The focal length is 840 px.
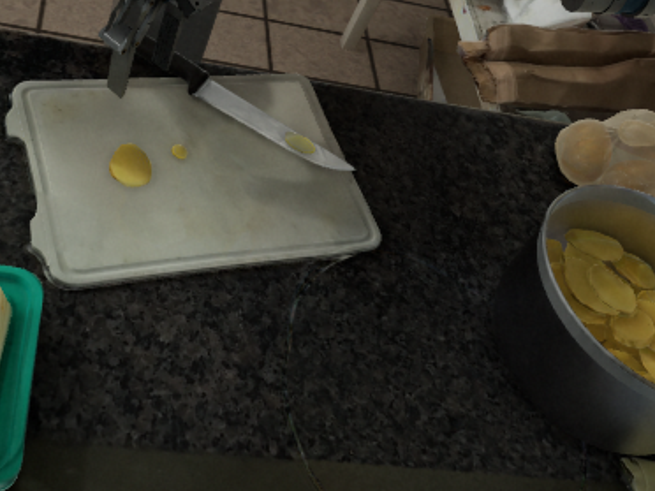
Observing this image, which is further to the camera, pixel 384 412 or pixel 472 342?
pixel 472 342

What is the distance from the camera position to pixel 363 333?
2.878ft

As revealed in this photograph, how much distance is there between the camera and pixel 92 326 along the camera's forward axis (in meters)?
0.768

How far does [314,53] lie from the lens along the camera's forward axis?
2553 millimetres

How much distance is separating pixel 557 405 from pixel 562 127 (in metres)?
0.462

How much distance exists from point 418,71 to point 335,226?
1.844 metres

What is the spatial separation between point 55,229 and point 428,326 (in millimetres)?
396

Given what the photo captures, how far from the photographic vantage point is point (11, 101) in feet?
2.857

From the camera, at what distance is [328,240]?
36.16 inches

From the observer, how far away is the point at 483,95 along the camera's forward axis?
1688 millimetres

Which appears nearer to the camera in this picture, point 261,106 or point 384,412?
point 384,412

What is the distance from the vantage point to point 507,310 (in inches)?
35.37

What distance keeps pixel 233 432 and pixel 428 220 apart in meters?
0.365

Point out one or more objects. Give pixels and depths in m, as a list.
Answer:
- large knife (178, 67): 0.964 m
- deep metal pot (636, 219): 0.975 m
- white cutting board (182, 215): 0.866 m
- brown paper bag (534, 65): 1.702 m

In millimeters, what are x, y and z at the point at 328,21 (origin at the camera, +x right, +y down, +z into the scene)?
(4, -715, 2668)

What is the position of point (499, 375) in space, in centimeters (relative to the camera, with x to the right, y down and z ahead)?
(17.0, 13.0, 91.0)

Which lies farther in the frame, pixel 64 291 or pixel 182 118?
pixel 182 118

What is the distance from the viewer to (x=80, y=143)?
0.869 m
